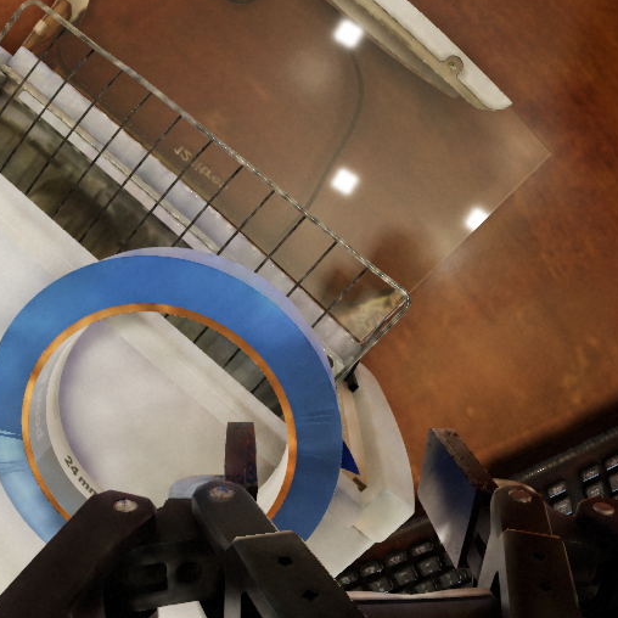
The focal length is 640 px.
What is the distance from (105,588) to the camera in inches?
4.57

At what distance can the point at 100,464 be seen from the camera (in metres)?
0.207

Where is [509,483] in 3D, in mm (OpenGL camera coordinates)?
(48, -41, -144)

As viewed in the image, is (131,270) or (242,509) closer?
(242,509)

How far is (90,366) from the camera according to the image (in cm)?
20.0

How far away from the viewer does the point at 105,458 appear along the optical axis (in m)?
0.206

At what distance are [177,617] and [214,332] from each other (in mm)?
191

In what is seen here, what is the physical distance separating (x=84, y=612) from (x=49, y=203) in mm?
324

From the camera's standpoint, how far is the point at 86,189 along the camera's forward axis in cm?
36.3

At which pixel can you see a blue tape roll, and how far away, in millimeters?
[20,461], 178 millimeters

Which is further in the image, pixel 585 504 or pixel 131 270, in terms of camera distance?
pixel 131 270

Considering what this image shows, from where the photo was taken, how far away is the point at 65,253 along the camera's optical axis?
7.52 inches

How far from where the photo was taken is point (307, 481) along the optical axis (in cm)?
18.0

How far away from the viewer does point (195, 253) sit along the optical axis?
184 millimetres

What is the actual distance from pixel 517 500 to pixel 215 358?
0.278m

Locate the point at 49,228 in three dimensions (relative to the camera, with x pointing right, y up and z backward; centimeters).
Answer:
(-8.4, 2.8, -19.6)

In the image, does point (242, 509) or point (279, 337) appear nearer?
point (242, 509)

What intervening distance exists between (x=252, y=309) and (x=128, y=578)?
0.081 metres
